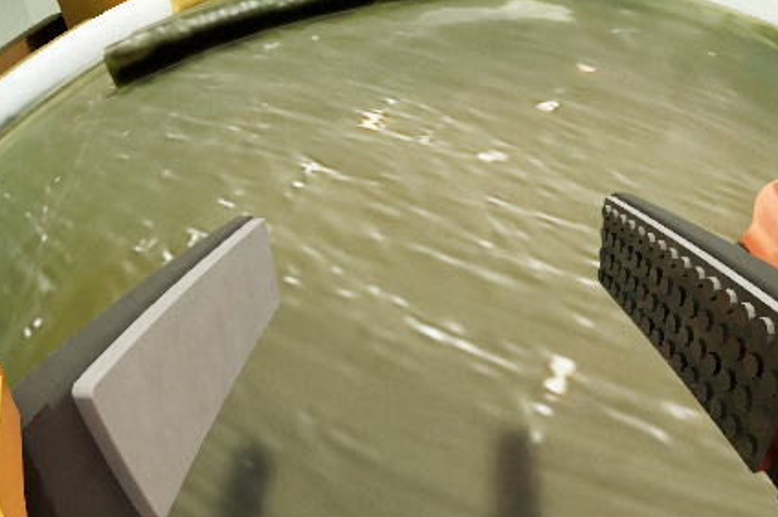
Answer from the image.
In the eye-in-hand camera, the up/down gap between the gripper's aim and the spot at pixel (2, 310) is 5.0 cm down.
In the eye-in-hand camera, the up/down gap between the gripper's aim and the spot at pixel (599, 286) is 4.0 cm down.
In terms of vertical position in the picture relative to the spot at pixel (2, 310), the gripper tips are further up.
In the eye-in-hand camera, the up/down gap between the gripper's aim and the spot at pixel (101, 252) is 3.0 cm down.
